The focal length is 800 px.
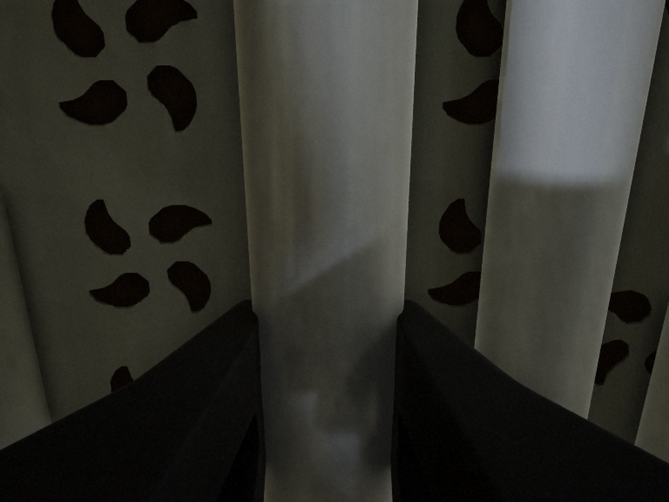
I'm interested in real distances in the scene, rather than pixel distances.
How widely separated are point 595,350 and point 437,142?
0.035 metres

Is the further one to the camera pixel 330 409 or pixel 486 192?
pixel 486 192

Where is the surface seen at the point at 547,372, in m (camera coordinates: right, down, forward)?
(0.028, 0.016, 0.105)

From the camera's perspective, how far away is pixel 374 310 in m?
0.083

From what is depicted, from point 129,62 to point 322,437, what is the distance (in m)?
0.054

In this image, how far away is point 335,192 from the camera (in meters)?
0.075

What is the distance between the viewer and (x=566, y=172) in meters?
0.092

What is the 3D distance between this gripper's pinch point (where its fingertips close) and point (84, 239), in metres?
0.041

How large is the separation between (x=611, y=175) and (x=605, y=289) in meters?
0.017

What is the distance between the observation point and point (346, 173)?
0.074 m

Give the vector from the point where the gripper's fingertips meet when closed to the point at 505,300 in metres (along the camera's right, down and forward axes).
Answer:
(0.023, -0.005, 0.003)

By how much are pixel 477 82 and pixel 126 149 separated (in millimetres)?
48

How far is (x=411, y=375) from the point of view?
74 mm

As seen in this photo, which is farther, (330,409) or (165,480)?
(330,409)

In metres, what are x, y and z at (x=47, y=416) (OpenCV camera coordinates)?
(-0.047, 0.027, 0.131)

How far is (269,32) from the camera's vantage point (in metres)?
0.069

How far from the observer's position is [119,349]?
126mm

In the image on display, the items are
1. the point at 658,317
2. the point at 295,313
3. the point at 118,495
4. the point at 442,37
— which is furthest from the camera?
the point at 658,317

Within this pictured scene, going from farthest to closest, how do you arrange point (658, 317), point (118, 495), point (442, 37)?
point (658, 317) → point (442, 37) → point (118, 495)

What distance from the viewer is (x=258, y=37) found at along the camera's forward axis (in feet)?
0.230

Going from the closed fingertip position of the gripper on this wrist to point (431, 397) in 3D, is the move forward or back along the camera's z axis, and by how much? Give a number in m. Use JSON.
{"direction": "back", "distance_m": 0.037}

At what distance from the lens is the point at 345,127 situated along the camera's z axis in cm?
7.2

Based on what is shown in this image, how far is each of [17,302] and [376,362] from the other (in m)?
0.061

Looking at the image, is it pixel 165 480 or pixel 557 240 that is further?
pixel 557 240

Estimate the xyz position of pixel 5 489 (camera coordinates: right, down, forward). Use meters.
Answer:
(-0.018, 0.013, 0.045)

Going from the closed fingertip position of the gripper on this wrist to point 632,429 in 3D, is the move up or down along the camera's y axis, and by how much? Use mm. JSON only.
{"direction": "down", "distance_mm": 18}
